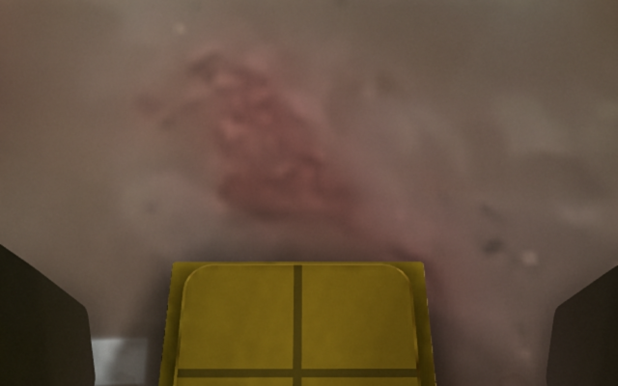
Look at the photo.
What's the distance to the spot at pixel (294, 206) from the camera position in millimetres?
Around 113 millimeters
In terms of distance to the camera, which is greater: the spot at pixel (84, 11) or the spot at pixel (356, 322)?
The spot at pixel (84, 11)
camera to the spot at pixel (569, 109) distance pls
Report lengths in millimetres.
Around 124 millimeters
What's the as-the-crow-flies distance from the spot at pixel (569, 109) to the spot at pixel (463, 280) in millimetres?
Around 41 millimeters
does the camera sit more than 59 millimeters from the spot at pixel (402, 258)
Yep
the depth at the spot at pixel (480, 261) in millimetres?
Around 108 millimeters
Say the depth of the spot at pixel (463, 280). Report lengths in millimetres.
Around 106 millimeters
